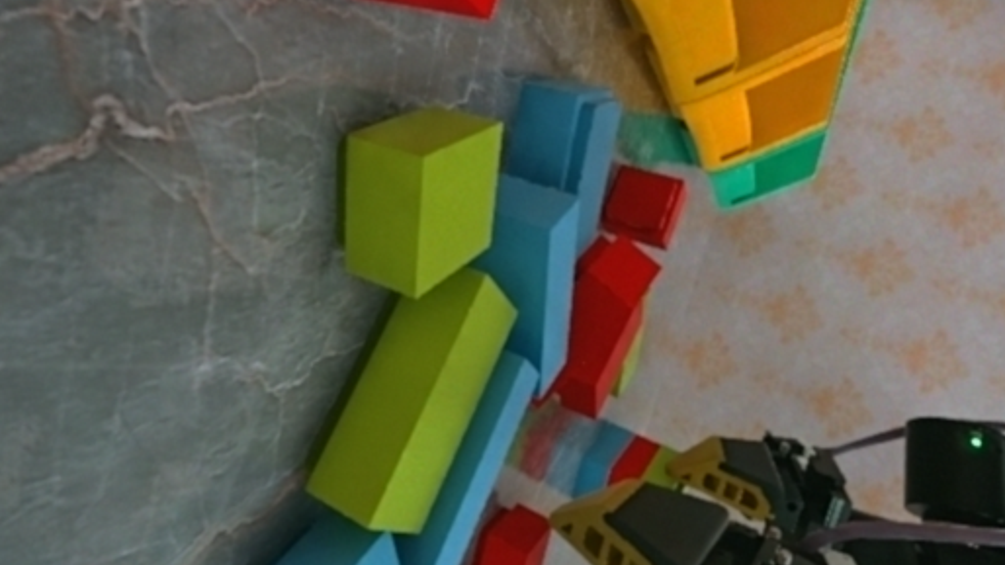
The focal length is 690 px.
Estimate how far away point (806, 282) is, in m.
0.70
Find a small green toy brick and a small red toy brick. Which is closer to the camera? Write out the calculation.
Small green toy brick: at (421, 227), depth ≈ 13.7 cm
Small red toy brick: at (507, 538), depth ≈ 29.7 cm
Compare the depths: 13.7 < 29.7
Closer to the camera: small green toy brick
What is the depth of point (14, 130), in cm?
8.9
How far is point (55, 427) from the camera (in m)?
0.11
